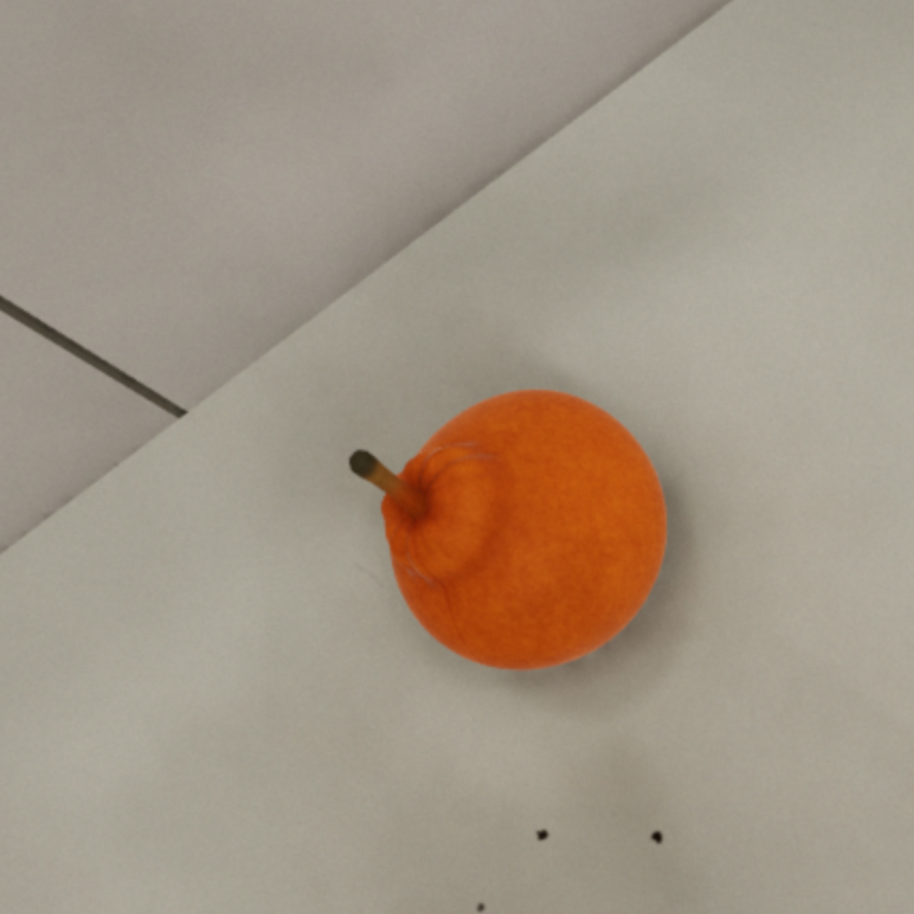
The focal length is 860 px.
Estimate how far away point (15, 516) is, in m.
0.390
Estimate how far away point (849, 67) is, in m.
0.293
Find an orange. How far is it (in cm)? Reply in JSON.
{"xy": [488, 544], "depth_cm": 21.9}
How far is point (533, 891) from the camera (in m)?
0.267
